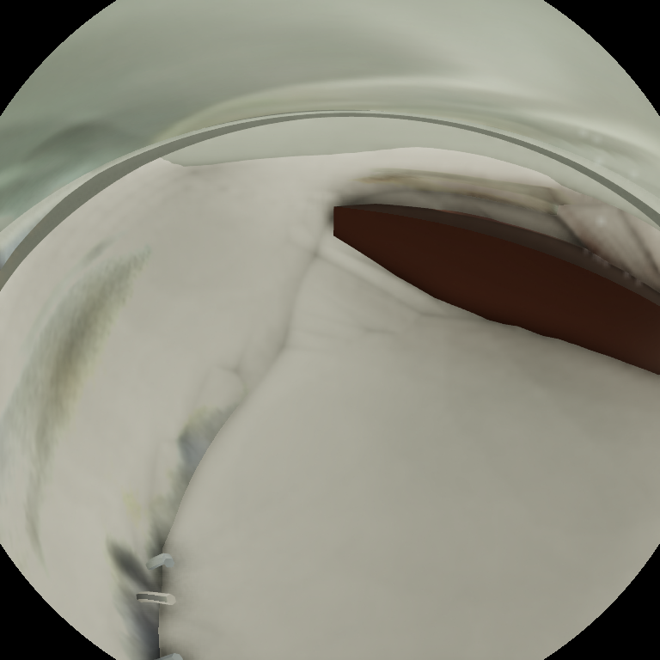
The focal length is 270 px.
depth reading for the point at 608,345 ... 12.2cm
depth reading for the point at 134,332 ... 7.8cm
depth reading for the point at 362,504 ... 7.9cm
depth reading for the point at 545,204 ... 13.5cm
depth reading for the point at 287,525 ... 7.2cm
depth reading for the point at 120,427 ... 6.5cm
line length the point at 362,504 to the point at 479,317 ... 13.5cm
